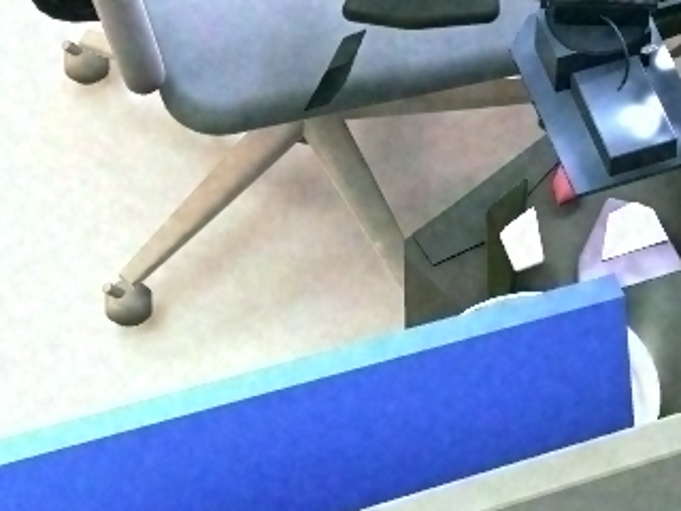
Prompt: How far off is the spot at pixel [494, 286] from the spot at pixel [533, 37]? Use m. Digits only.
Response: 0.27

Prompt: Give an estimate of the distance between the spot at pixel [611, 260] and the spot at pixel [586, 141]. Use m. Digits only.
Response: 0.20

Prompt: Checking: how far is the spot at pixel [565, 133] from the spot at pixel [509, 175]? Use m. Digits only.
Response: 0.24

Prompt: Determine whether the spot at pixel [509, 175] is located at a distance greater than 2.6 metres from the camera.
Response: Yes.

